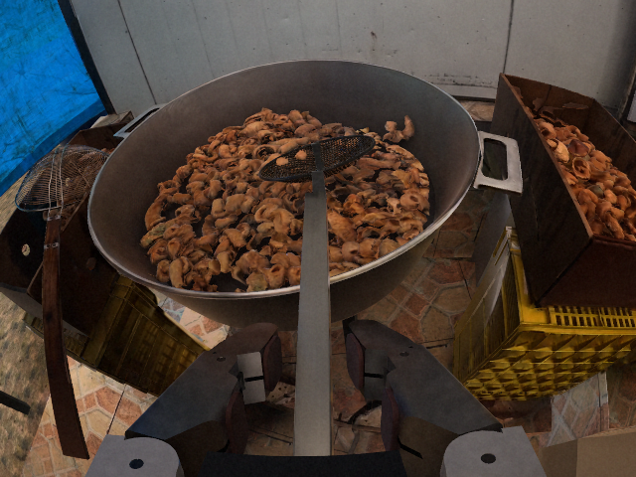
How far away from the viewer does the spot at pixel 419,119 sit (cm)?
56.3 centimetres
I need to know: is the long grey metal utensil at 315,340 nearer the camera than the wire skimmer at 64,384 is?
yes
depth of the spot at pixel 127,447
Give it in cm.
7.7 centimetres
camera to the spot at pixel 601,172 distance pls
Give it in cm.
39.5 centimetres
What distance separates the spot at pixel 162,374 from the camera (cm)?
67.4 centimetres
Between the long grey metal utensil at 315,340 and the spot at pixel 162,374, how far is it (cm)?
66.5 centimetres
